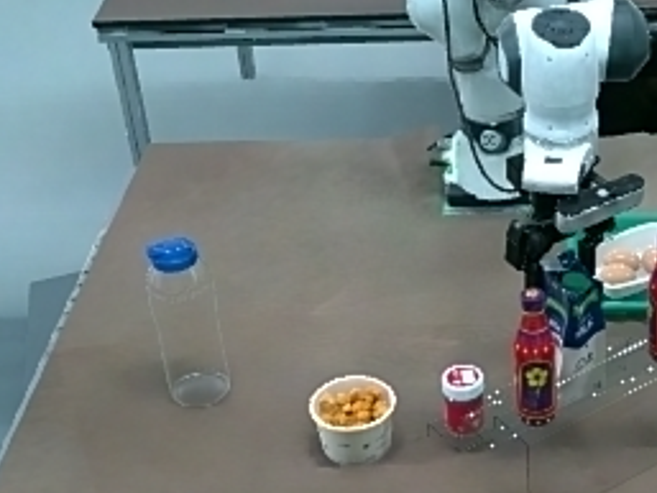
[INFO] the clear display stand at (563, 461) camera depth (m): 1.91
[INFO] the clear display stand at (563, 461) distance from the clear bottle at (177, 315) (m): 0.58
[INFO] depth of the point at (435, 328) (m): 2.34
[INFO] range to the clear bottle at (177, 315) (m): 2.15
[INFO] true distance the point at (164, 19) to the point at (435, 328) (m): 1.31
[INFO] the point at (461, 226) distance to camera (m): 2.57
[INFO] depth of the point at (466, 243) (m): 2.52
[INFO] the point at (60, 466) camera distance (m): 2.16
